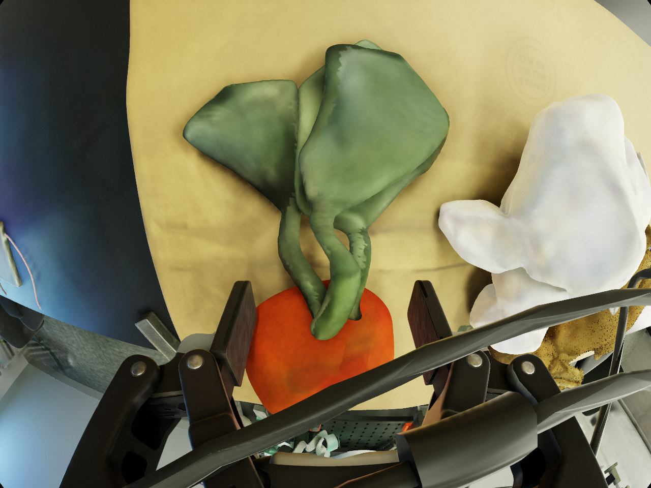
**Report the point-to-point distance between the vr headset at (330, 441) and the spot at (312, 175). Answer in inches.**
about 26.9 inches

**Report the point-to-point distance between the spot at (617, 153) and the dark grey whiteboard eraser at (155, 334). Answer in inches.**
about 27.2 inches

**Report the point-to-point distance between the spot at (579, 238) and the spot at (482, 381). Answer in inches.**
about 2.7 inches

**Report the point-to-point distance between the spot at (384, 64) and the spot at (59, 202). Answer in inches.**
about 26.6 inches

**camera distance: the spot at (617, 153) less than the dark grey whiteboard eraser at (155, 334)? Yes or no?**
yes

